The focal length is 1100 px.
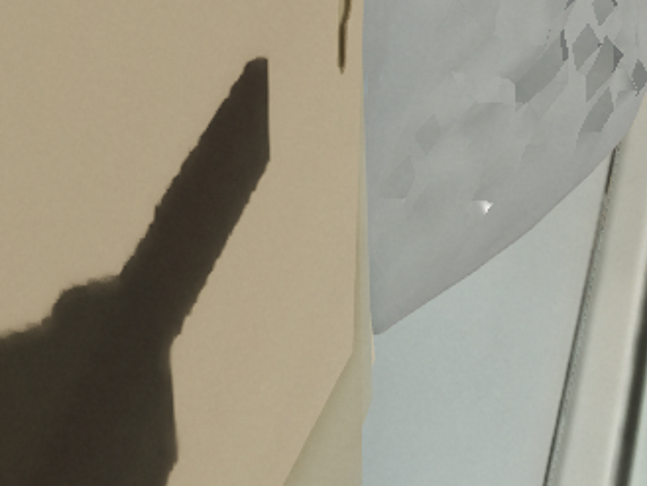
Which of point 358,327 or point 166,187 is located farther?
point 358,327

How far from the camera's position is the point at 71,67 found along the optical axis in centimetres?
12.5

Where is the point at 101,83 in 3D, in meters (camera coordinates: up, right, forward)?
(0.019, -0.027, 0.133)

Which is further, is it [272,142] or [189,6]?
[272,142]

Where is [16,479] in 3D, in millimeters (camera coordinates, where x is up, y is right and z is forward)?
(-28, -36, 128)

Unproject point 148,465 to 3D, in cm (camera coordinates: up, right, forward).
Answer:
(-3.4, -2.7, 16.6)

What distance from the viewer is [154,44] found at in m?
0.145

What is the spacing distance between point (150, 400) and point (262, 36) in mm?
63

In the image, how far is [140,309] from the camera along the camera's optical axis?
0.505 feet

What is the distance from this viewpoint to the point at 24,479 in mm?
130

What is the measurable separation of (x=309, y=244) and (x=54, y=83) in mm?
114

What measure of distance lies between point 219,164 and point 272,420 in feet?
0.235

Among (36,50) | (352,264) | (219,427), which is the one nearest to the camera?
(36,50)

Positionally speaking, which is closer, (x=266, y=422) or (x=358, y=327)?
(x=266, y=422)

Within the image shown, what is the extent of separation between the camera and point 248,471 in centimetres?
21.6

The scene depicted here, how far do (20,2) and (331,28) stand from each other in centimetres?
11.4

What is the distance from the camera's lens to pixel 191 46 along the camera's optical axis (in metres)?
0.156

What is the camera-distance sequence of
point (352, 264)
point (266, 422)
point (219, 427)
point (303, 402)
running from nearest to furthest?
point (219, 427) < point (266, 422) < point (303, 402) < point (352, 264)

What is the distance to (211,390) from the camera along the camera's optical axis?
0.187m

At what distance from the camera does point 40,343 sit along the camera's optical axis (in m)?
0.128

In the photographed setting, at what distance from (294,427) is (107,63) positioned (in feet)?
0.420

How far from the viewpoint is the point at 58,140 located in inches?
4.91

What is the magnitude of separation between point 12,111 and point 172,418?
7.1 cm
